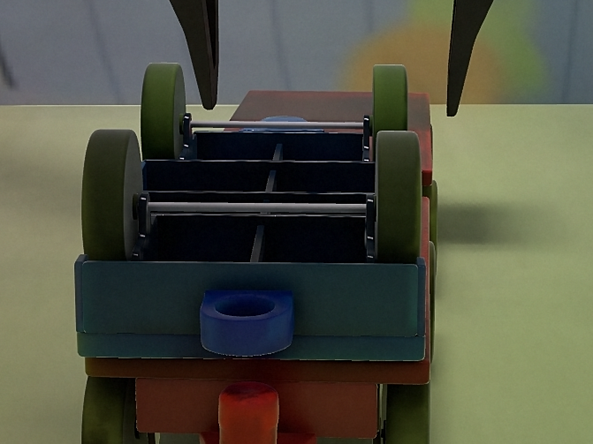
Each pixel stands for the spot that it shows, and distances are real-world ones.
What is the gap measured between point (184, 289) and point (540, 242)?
0.950ft

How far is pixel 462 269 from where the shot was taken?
569 millimetres

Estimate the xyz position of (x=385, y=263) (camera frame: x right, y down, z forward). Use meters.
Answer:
(0.019, 0.009, 0.351)

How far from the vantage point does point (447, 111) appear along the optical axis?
60.4 centimetres

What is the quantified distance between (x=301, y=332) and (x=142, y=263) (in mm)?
36

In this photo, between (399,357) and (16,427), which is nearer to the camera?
(399,357)

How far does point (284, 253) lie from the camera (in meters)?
0.387

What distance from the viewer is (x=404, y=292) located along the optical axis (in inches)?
13.28

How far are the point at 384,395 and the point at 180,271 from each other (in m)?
0.125

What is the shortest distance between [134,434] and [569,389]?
138mm

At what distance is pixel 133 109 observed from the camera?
0.873m

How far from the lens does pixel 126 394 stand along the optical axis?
1.188 feet

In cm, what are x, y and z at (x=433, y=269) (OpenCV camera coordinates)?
(3.8, 1.3, 45.4)

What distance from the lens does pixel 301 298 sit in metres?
0.338

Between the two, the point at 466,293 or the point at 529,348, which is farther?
the point at 466,293

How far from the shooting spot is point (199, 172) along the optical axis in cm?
44.6

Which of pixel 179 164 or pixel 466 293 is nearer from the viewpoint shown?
pixel 179 164

